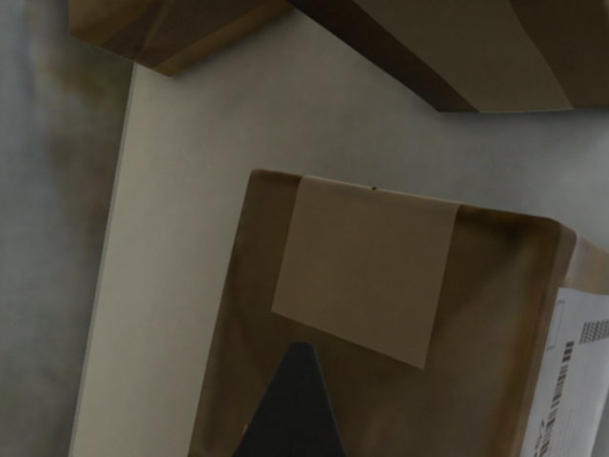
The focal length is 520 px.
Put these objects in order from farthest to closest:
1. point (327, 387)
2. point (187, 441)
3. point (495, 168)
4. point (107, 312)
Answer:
point (107, 312) → point (187, 441) → point (495, 168) → point (327, 387)

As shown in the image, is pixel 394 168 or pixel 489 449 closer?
pixel 489 449

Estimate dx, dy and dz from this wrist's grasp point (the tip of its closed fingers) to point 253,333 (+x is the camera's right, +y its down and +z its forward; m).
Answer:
(-0.013, 0.000, 0.028)

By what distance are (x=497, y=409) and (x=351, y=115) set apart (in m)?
0.231

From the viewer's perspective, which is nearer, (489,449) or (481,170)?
(489,449)

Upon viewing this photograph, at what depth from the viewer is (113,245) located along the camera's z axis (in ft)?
1.437

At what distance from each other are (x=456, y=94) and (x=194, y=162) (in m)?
0.215

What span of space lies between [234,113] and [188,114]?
0.164ft

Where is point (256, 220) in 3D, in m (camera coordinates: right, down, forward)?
(-0.013, -0.002, 0.141)

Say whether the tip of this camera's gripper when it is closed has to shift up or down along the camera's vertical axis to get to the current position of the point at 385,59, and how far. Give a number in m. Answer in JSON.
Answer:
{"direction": "up", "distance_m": 0.096}

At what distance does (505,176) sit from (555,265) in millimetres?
160

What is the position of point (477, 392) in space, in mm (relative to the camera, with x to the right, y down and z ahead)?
(34, 32, 99)

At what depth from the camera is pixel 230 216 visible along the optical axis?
357 mm

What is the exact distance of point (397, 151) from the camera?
28.3 cm

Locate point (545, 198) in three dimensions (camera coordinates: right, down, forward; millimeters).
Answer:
(110, -14, 232)

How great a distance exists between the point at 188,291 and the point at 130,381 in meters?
0.092

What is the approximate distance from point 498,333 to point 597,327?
6.7cm

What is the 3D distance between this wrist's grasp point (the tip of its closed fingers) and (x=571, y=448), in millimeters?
100

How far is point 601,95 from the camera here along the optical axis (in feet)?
0.679

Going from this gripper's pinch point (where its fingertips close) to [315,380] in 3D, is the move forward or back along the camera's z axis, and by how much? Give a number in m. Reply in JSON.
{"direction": "back", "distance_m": 0.019}

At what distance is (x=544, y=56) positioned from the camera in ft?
0.594

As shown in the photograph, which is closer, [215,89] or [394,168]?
[394,168]

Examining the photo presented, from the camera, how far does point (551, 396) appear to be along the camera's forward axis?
117 mm

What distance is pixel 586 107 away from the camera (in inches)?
8.75

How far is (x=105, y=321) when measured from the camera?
17.03 inches

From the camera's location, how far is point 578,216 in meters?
0.223

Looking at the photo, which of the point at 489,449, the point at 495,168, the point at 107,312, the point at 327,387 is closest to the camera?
the point at 489,449
